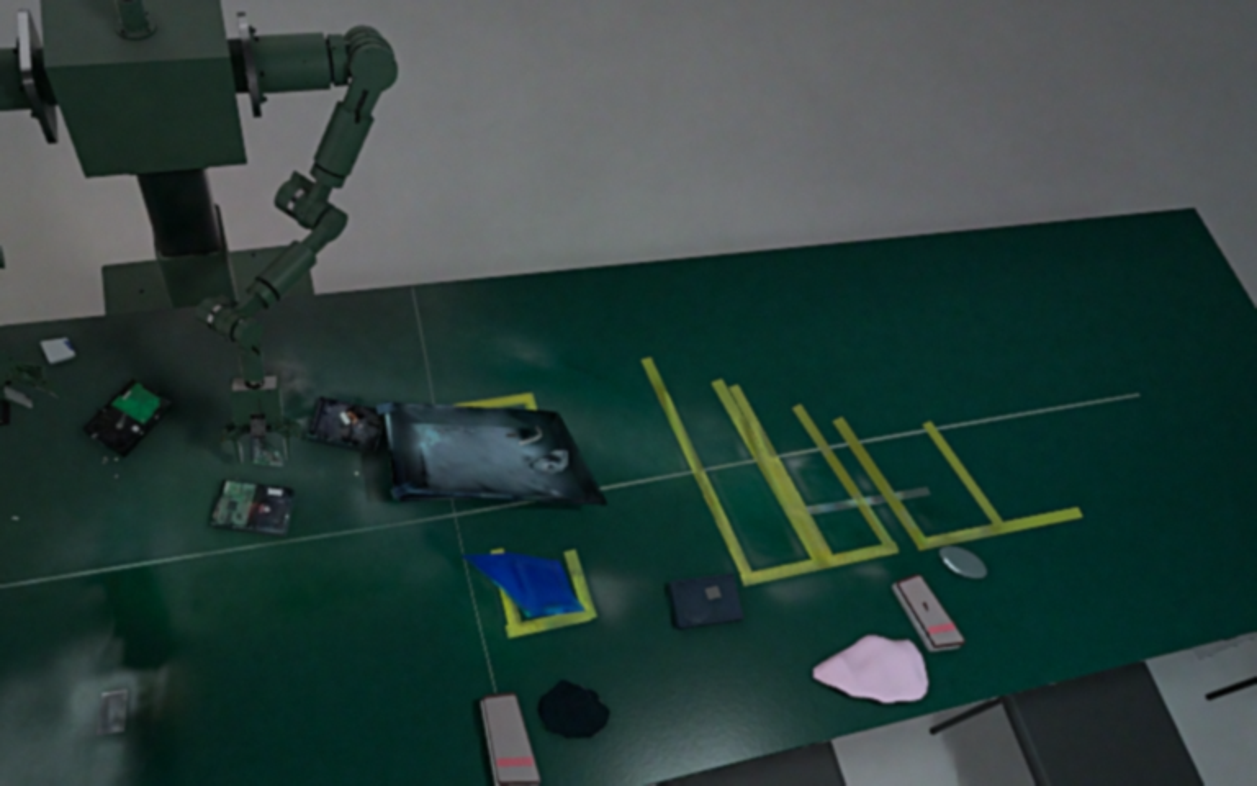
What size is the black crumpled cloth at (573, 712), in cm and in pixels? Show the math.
Physical span ≈ 12.5 cm
Endpoints: (551, 687), (594, 735)
Span in pixels = √((594 − 551)² + (735 − 687)²) = 64 px
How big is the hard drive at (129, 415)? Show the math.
Physical span ≈ 15.0 cm
Endpoints: (101, 444), (154, 391)
Span in pixels = √((154 − 101)² + (444 − 391)²) = 75 px
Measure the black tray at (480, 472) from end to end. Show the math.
Physical span ≈ 40.8 cm
Endpoints: (389, 450), (582, 456)
Span in pixels = √((582 − 389)² + (456 − 450)²) = 193 px
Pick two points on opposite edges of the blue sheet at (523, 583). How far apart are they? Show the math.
Physical span ≈ 12.9 cm
Endpoints: (521, 555), (526, 615)
Span in pixels = √((526 − 521)² + (615 − 555)²) = 60 px
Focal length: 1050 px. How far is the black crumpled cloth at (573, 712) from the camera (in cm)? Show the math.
Distance = focal length × physical span / span in pixels = 1050 × 12.5 / 64 = 205.1 cm
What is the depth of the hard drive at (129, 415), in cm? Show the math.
Distance = focal length × physical span / span in pixels = 1050 × 15.0 / 75 = 210.0 cm
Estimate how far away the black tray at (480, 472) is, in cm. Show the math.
Distance = focal length × physical span / span in pixels = 1050 × 40.8 / 193 = 222.0 cm
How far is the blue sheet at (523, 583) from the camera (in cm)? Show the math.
Distance = focal length × physical span / span in pixels = 1050 × 12.9 / 60 = 225.8 cm
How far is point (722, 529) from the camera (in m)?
2.37
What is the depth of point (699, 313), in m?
2.65
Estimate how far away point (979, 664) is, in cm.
233.5
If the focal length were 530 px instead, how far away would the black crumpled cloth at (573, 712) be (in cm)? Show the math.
Distance = focal length × physical span / span in pixels = 530 × 12.5 / 64 = 103.5 cm
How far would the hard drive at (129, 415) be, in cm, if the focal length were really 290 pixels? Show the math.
Distance = focal length × physical span / span in pixels = 290 × 15.0 / 75 = 58.0 cm
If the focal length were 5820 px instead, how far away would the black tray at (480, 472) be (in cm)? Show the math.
Distance = focal length × physical span / span in pixels = 5820 × 40.8 / 193 = 1230.3 cm
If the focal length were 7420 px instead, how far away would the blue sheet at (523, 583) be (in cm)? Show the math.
Distance = focal length × physical span / span in pixels = 7420 × 12.9 / 60 = 1595.3 cm
